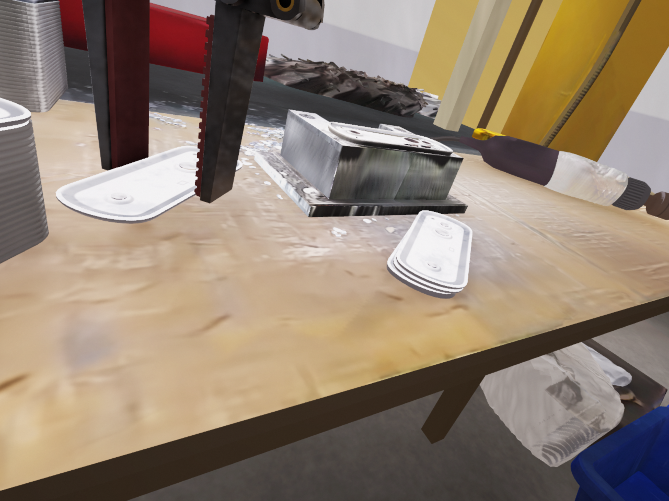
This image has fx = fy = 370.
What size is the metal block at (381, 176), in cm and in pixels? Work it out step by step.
Real size ≈ 15.0 cm
Opposite edges: (254, 156), (451, 187)
Apparent size = √((451 − 254)² + (187 − 156)²) = 199 px
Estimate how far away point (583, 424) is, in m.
0.796
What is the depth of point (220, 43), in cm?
13.0
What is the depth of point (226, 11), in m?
0.125
